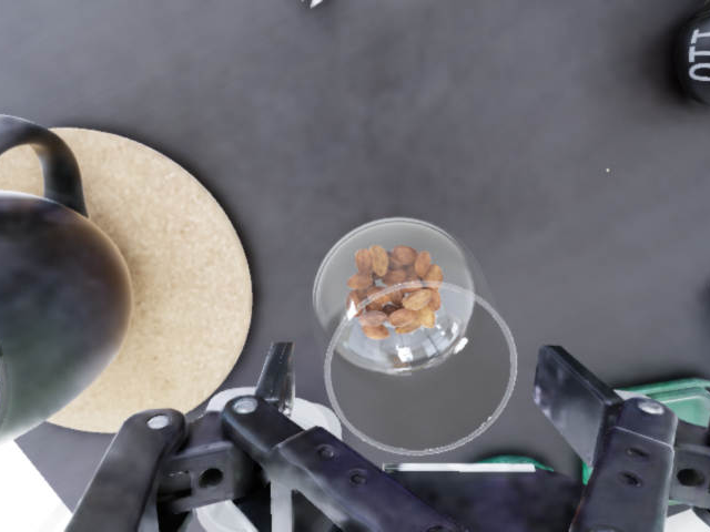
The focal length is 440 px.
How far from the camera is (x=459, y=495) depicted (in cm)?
8.4

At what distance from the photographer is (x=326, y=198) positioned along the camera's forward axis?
0.825ft

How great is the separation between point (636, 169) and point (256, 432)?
25.3cm

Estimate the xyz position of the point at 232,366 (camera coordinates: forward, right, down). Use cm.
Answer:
(26.7, -7.4, 6.1)

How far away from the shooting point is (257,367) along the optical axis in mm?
277

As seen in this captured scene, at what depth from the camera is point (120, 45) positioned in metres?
0.229

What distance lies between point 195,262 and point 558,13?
233mm

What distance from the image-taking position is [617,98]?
24.1 centimetres

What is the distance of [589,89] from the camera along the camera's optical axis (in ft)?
0.786

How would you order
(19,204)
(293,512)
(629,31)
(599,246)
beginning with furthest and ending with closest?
1. (599,246)
2. (629,31)
3. (19,204)
4. (293,512)

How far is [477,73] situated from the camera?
0.775 ft

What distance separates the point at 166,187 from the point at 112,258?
0.051m

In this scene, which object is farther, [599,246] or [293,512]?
[599,246]

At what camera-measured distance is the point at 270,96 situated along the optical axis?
23.7 cm

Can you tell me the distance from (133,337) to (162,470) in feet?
0.637

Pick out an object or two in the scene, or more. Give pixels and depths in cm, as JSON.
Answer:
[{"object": "clear glass container", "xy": [435, 402], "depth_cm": 20.5}]

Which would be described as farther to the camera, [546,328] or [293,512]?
[546,328]

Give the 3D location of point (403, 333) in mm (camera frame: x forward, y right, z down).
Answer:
(258, 28, 39)
